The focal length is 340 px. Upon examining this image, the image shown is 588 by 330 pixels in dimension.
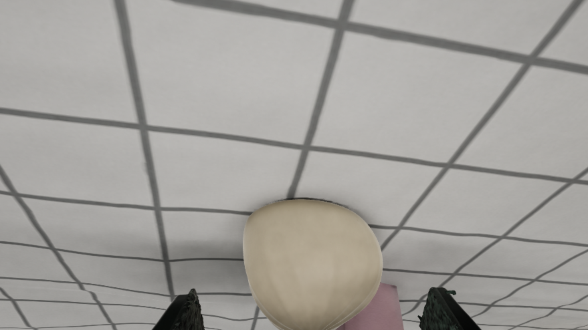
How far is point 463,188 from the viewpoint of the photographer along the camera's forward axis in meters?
0.12

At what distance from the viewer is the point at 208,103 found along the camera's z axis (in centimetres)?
9.2

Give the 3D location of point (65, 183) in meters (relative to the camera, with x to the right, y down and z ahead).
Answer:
(-0.077, 0.006, 0.116)

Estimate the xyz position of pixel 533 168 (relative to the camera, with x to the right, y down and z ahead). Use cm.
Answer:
(7.9, 0.1, 11.2)

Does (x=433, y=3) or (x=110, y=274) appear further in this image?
(x=110, y=274)

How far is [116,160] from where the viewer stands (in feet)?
0.35

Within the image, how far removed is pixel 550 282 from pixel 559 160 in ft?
0.37

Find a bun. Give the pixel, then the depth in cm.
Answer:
(287, 252), 10.8 cm

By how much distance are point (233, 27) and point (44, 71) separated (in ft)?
0.16

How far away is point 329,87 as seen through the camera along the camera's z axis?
0.288 feet

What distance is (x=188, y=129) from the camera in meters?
0.10

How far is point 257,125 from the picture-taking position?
0.10m

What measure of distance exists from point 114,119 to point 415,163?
0.299 feet

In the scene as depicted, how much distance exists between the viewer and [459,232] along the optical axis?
0.14 meters

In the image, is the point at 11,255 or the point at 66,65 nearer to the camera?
the point at 66,65

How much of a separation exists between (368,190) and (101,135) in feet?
0.28

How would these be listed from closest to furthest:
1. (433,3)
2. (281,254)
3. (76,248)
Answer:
(433,3)
(281,254)
(76,248)

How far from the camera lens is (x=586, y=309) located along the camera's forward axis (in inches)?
8.70
